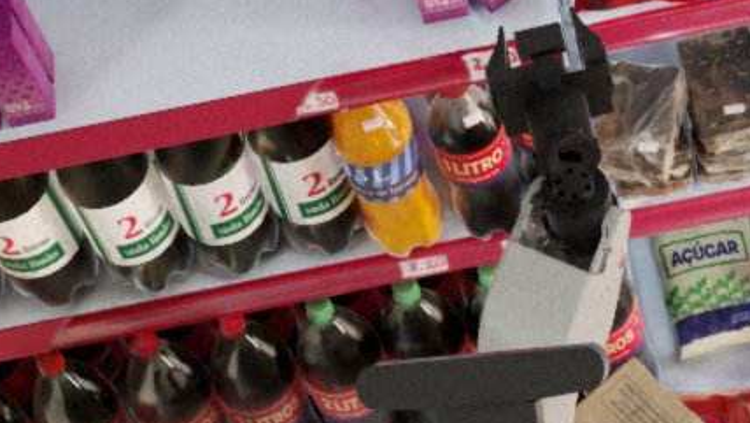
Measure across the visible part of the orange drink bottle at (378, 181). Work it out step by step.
Real size ≈ 7.8 cm
Edge pixels: (354, 190), (423, 166)
Size in pixels = √((423 - 354)² + (190 - 166)²) = 73 px
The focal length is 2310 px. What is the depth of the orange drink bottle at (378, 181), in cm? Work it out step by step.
Depth = focal length · real size / size in pixels = 2310 · 7.8 / 73 = 246.8 cm
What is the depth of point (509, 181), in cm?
250.2
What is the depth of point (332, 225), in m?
2.53
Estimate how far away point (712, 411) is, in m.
2.70
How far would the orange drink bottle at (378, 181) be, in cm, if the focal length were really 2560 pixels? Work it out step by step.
Depth = focal length · real size / size in pixels = 2560 · 7.8 / 73 = 273.5 cm
